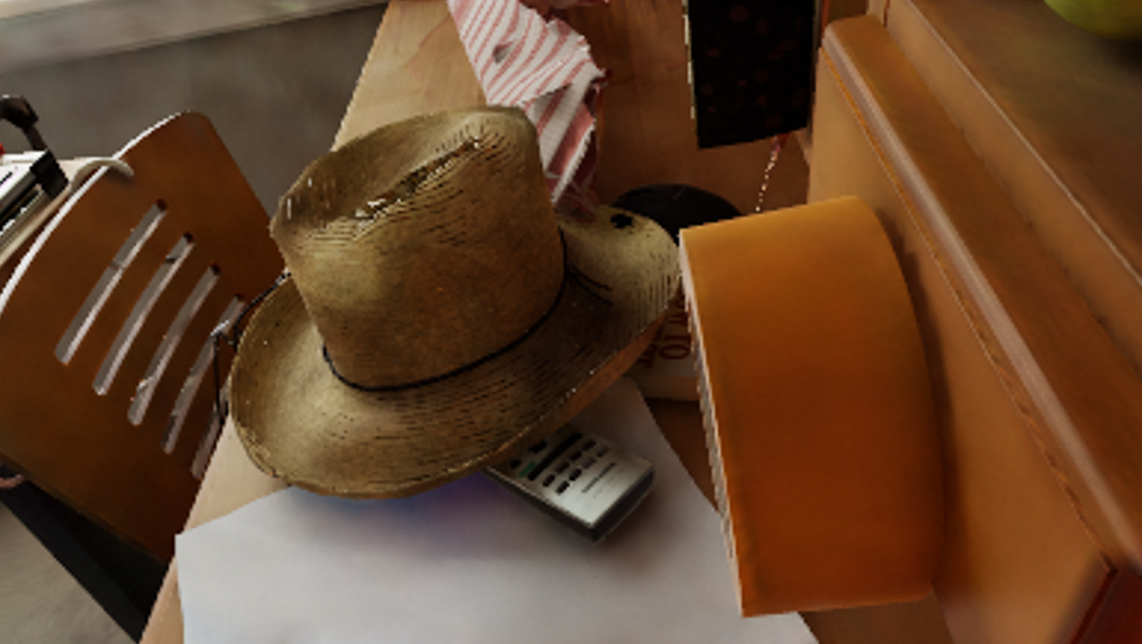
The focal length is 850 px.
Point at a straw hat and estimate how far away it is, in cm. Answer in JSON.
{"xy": [354, 339], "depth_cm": 48.4}
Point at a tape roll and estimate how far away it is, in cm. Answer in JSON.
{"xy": [787, 425], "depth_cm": 19.8}
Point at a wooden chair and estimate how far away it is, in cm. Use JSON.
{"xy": [10, 422], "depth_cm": 59.2}
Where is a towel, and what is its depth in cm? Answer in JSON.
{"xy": [544, 75], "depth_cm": 65.0}
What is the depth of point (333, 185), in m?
0.508
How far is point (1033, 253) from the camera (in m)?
0.175
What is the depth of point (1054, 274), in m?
0.170
